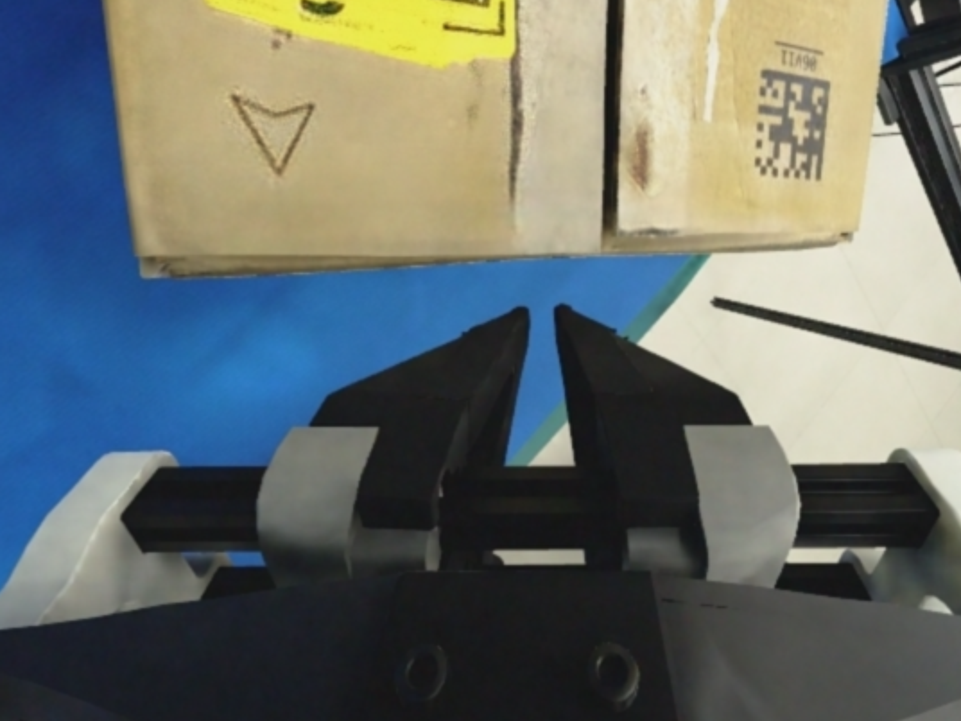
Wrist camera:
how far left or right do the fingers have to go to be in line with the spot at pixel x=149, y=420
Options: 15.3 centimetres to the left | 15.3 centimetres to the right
15.3 centimetres to the left
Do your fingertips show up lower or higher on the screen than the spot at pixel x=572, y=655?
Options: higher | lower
higher
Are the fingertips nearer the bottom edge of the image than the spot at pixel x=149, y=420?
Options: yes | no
no
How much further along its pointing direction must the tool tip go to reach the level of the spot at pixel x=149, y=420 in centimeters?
0.9 centimetres.
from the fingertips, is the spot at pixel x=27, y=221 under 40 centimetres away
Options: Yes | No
Yes
